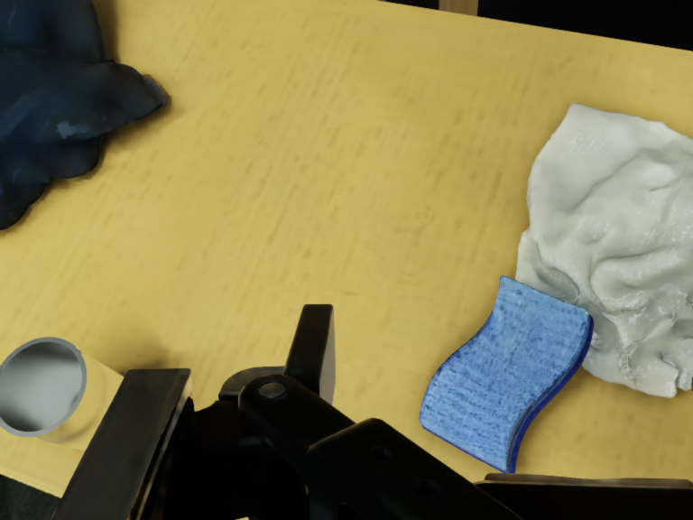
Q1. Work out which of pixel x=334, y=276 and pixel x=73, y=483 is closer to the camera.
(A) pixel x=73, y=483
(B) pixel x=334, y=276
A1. (A)

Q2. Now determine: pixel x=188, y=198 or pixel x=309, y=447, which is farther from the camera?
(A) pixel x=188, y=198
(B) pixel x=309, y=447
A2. (A)

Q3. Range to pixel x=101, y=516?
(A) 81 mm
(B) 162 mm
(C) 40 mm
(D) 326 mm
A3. (A)

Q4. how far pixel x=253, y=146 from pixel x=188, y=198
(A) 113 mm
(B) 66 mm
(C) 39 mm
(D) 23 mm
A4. (B)

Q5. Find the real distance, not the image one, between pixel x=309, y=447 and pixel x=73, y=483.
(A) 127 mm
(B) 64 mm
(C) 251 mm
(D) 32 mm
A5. (D)

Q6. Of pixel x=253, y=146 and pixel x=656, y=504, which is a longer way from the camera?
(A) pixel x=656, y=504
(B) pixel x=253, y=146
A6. (B)

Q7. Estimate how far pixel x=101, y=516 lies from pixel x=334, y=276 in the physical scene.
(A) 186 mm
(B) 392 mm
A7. (B)

